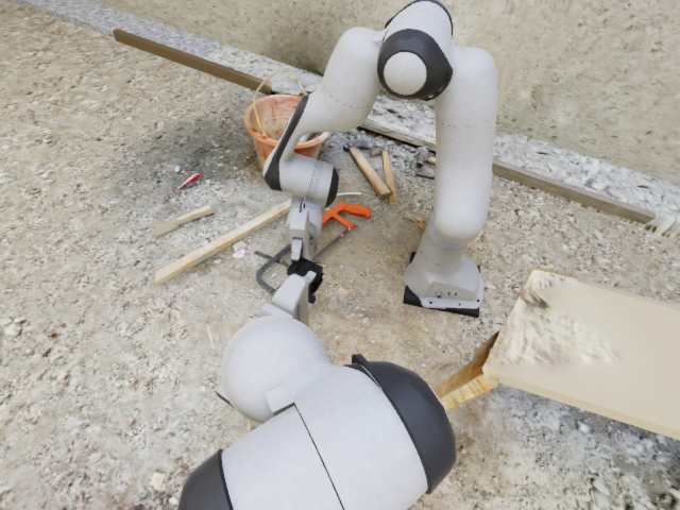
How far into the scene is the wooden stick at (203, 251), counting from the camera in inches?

About 45.3 in.

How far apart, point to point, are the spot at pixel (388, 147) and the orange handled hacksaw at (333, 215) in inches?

roughly 16.4 in

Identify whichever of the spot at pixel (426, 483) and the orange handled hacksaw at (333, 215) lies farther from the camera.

The orange handled hacksaw at (333, 215), it's more distant.

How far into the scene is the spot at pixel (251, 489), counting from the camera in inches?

About 10.4 in from the camera.

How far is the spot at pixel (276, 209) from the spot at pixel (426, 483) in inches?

Looks like 41.7 in.

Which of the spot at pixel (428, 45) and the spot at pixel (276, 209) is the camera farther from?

Looks like the spot at pixel (276, 209).

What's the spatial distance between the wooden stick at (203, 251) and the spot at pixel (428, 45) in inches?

32.4 in

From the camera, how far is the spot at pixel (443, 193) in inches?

Its depth is about 31.5 in.

